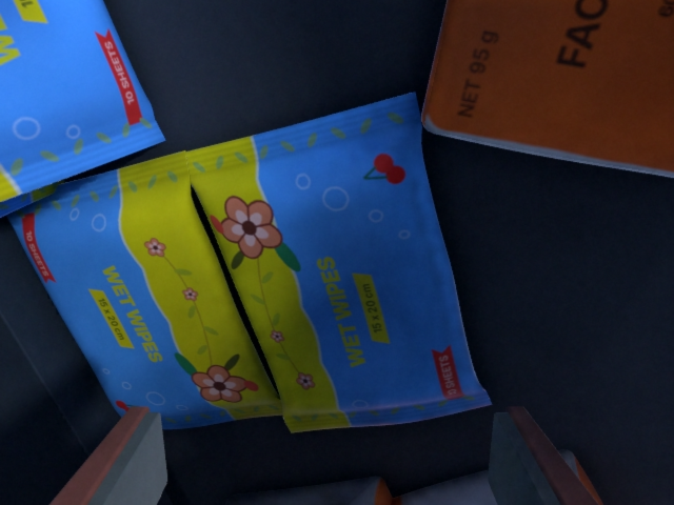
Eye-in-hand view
The distance between the camera and the point at x=57, y=55 comes out to 149 mm.
The point at x=98, y=479 lies at roughly 93 mm from the camera.
The point at x=136, y=273 lies at roughly 194 mm from the camera.
The distance between the camera and the point at x=521, y=181 comes out to 163 mm.
Going straight from the point at x=234, y=78 to the point at x=136, y=273 covers 84 mm.
Measured from the camera, the closer of the point at x=234, y=78 and the point at x=641, y=164 is the point at x=641, y=164.
